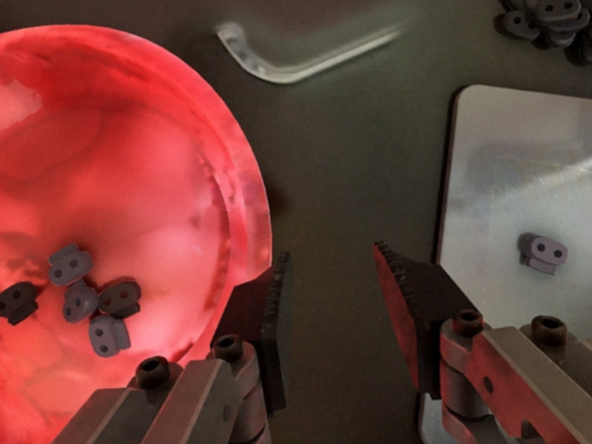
(1) How much should the hand move in the plane perpendicular to the gripper's axis to point right at the cord lock at <77, 262>?
(1) 5.2 inches left, then 1.0 inches down
(2) 5.2 inches right, then 1.0 inches down
(3) 5.2 inches left, then 1.0 inches up
(4) 5.2 inches right, then 1.0 inches up
Solution: 1
(2) What two moves in the plane perpendicular to the gripper's axis would put the TCP in line with pixel <28, 129>?
(1) 6.6 inches left, then 1.7 inches up
(2) 6.6 inches left, then 1.7 inches down
(3) 6.6 inches right, then 1.7 inches down
(4) 6.6 inches right, then 1.7 inches up
Solution: 1
(3) Tell me the horizontal and vertical moves to align the end effector with pixel <562, 307>.
(1) 4.9 inches left, then 1.9 inches up
(2) 4.9 inches left, then 1.9 inches down
(3) 4.9 inches right, then 1.9 inches up
(4) 4.9 inches right, then 1.9 inches down
Solution: 4
(4) Tell me the gap between the fingertips and pixel <94, 341>.
(1) 5.2 inches
(2) 9.8 inches
Solution: 1
(5) From the tips of the fingers, how far forward along the approach axis is the cord lock at <77, 262>?
(1) 3.9 inches
(2) 1.2 inches
(3) 2.2 inches
Solution: 3
(6) Forward distance along the approach axis, fingertips to pixel <562, 307>?
(1) 1.7 inches
(2) 3.4 inches
(3) 0.9 inches
(4) 6.7 inches
Solution: 1
